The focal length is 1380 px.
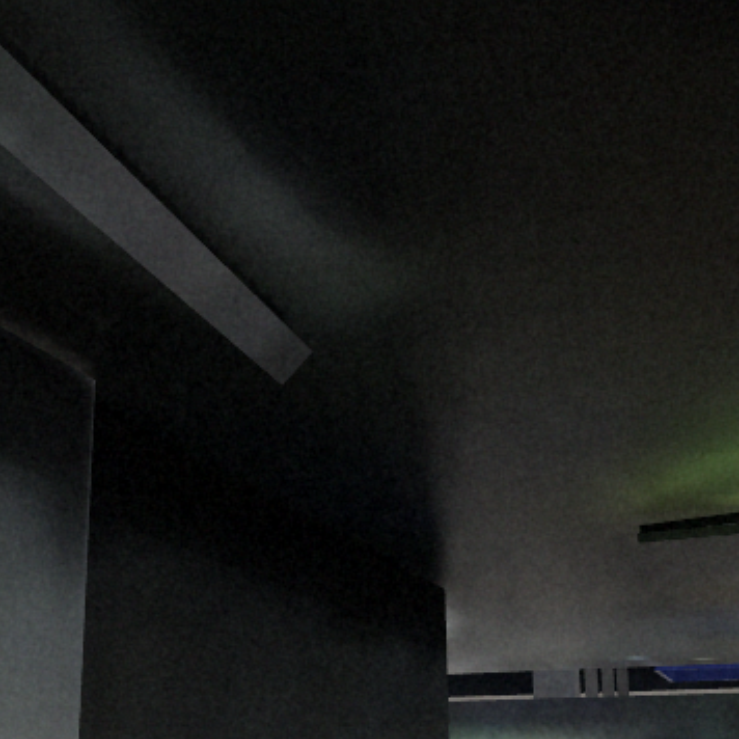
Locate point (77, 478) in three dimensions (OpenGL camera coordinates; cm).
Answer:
(-4.0, -1.5, -18.7)

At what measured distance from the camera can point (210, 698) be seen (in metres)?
0.23

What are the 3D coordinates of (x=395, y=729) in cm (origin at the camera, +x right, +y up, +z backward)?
(0.6, -8.3, -31.5)

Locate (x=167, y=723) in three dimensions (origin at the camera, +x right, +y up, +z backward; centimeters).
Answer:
(-3.2, -5.5, -21.1)

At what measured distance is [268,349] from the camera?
16.4cm

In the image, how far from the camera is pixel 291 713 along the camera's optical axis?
0.847 ft

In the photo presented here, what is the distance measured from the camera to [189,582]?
0.22m

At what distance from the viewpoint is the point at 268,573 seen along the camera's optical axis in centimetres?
25.6

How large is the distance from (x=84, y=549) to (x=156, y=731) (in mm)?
38

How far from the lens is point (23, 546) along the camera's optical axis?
17.2 cm

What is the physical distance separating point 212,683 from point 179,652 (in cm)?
1.3

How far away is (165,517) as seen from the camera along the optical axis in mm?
218

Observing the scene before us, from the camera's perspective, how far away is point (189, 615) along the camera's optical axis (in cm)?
22.3

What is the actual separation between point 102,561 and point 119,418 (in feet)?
0.07

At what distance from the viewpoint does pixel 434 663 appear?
0.35 metres
